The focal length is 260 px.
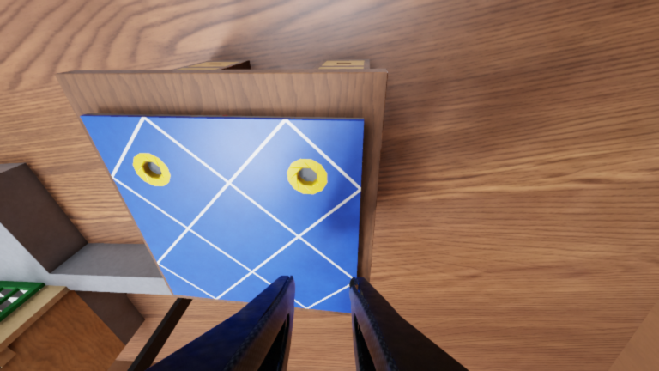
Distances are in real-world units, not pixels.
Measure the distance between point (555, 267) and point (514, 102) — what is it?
0.200 meters

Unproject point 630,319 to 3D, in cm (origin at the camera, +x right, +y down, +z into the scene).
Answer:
(35.5, 15.8, 31.1)

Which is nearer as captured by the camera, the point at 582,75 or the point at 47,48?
the point at 582,75

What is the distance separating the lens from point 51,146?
285 millimetres

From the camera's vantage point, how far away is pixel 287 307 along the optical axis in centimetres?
9.0

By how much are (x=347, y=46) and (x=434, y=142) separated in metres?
0.107

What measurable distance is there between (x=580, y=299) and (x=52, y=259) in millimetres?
631

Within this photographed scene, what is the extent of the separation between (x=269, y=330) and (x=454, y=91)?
209mm

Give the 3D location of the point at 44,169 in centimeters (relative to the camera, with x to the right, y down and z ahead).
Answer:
(-33.0, -1.8, 30.4)

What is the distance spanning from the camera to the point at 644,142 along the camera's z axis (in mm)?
208

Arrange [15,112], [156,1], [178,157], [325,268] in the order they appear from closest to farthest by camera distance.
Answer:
[178,157] → [325,268] → [156,1] → [15,112]

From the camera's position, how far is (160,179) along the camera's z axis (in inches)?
5.06

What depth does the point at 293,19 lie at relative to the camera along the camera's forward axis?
0.194 metres

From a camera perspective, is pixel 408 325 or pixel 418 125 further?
pixel 418 125

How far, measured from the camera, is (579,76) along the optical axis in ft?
0.623

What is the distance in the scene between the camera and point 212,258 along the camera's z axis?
0.510 feet

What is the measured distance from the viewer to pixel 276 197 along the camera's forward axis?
0.125m
